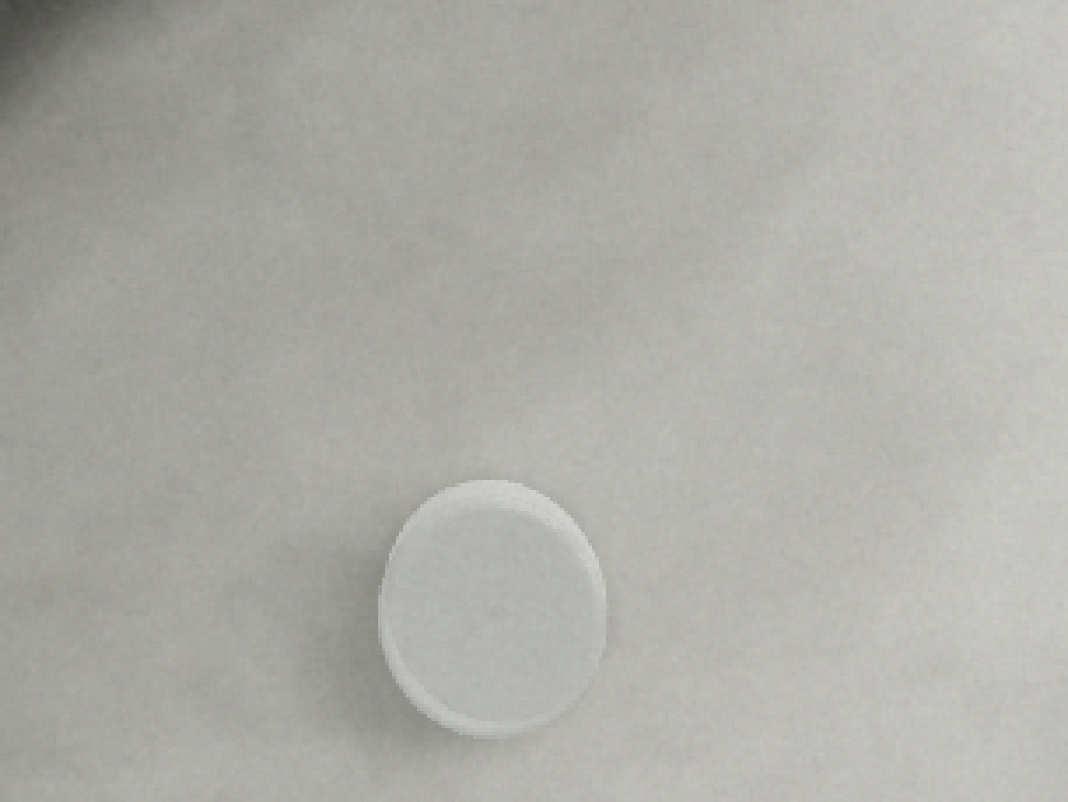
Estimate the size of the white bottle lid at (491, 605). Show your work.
Actual span ≈ 2.9 cm
Edge pixels: (491, 479), (491, 738)
Span in the image = 738 − 479 = 259 px
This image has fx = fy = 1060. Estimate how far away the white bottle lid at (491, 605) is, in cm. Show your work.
Distance = focal length × actual span ÷ span in the image = 1060 × 2.9 ÷ 259 = 11.9 cm
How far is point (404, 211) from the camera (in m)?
0.119
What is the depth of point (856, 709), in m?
0.127
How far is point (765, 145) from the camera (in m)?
0.118
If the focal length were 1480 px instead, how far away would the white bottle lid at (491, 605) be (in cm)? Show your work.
Distance = focal length × actual span ÷ span in the image = 1480 × 2.9 ÷ 259 = 16.6 cm
